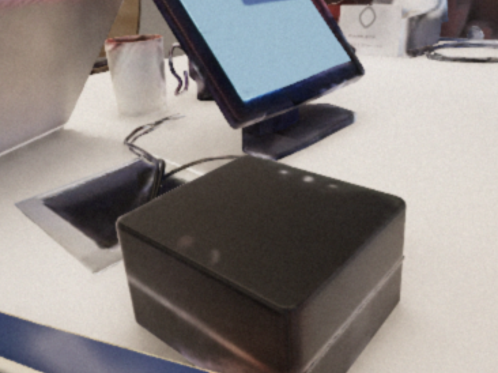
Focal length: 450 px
**Question:** Judging by the image, how wide do you think the cup at pixel x=147, y=60 is? Use centimeters.
**Answer:** I'd put it at 7.9 cm.

**Question:** What depth does the camera see the tablet at pixel x=289, y=56 at? Use centimeters.
**Answer:** The depth is 51.1 cm.

